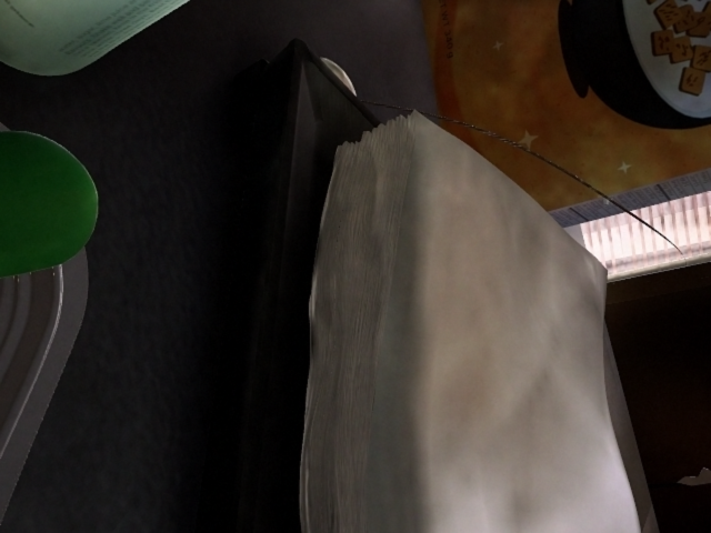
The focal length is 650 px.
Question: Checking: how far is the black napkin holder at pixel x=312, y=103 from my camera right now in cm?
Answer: 25.5 cm

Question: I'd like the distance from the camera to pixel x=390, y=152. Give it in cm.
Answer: 23.5 cm

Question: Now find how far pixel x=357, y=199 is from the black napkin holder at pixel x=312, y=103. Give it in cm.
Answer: 5.3 cm

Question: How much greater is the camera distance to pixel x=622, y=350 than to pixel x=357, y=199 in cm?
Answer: 98.1 cm

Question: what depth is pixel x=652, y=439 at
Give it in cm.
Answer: 119.8 cm

